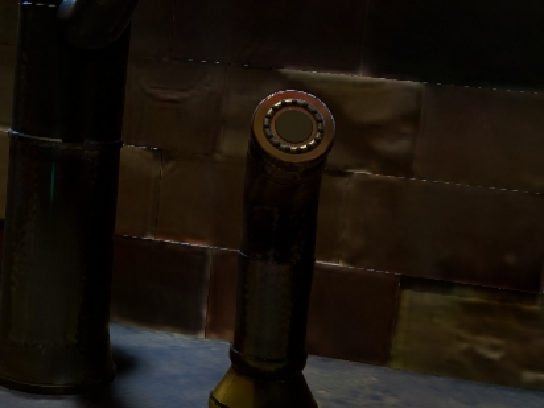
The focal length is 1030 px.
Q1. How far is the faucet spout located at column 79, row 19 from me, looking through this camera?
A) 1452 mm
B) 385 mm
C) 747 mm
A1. B

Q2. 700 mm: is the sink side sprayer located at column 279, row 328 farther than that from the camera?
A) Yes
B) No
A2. B

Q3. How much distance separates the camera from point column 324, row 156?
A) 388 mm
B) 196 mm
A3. A

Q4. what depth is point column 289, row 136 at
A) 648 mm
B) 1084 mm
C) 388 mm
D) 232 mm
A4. C

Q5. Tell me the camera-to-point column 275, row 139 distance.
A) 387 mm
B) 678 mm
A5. A

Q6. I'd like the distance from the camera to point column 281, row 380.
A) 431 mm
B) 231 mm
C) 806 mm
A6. A

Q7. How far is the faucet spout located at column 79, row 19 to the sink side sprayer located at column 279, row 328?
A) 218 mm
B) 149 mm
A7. B

